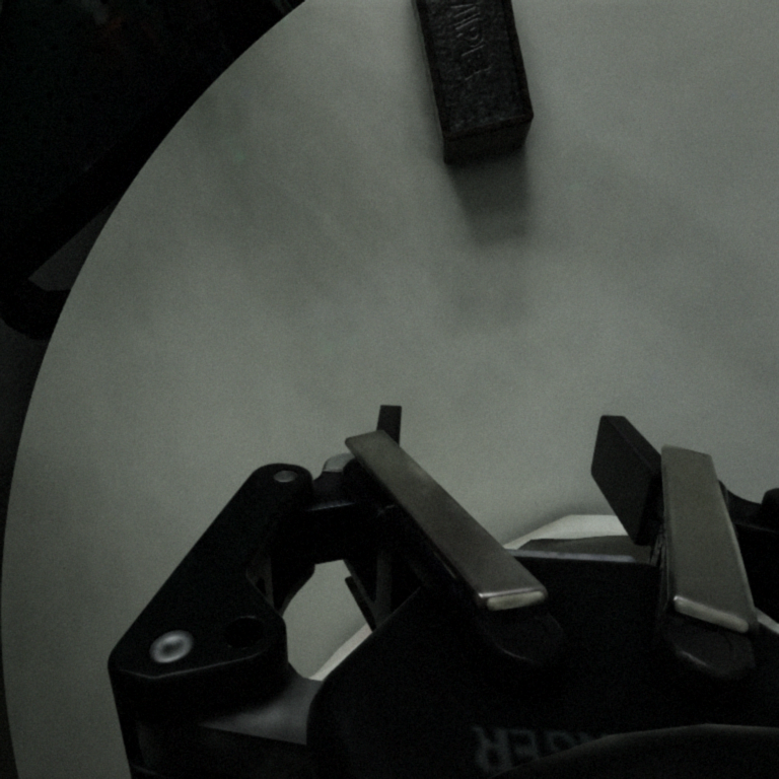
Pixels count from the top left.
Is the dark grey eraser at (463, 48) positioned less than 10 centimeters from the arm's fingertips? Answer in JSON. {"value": false}
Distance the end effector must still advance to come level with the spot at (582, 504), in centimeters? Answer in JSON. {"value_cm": 10.2}
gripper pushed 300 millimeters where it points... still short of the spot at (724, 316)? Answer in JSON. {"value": false}
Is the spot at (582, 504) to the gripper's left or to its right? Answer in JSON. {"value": "right"}
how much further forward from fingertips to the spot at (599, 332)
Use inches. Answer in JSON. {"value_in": 5.4}
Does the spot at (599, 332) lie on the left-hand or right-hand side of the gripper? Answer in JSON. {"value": "right"}
